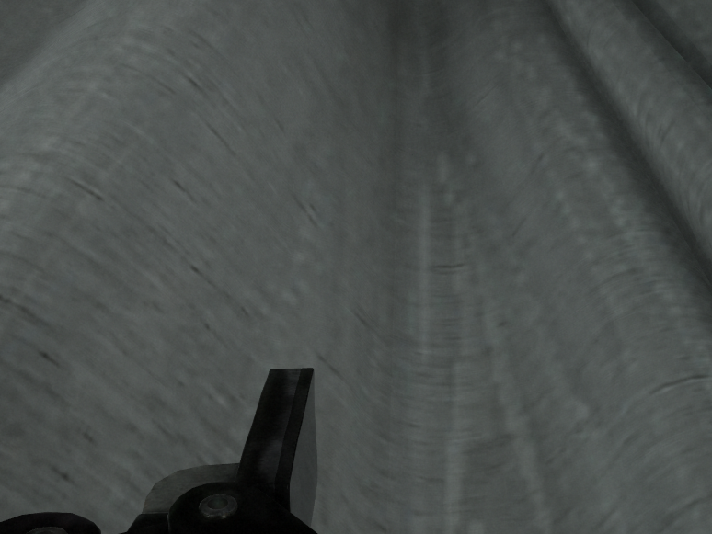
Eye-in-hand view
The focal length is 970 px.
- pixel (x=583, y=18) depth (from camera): 0.717 metres
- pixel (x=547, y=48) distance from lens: 0.749 metres
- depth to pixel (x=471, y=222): 0.569 metres
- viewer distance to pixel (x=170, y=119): 0.439 metres
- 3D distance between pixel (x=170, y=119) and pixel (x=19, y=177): 0.098 metres
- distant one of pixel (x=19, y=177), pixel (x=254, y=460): Pixel (x=19, y=177)
